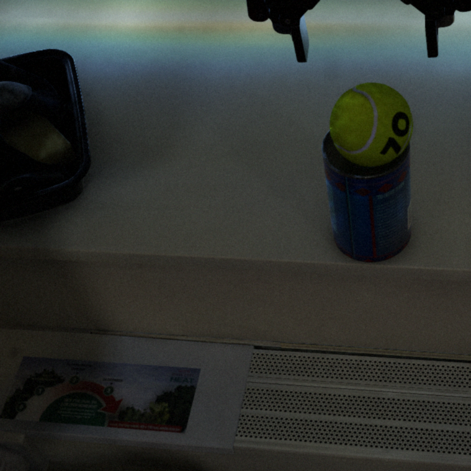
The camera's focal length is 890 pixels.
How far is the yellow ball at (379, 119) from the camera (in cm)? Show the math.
Real span ≈ 6.6 cm
Opposite edges: (335, 146), (407, 103)
Span in pixels = √((407 − 335)² + (146 − 103)²) = 84 px
Depth = focal length × real span / span in pixels = 890 × 6.6 / 84 = 69.9 cm
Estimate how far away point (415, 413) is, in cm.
90.0
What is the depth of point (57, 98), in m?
0.958
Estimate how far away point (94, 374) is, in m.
0.961
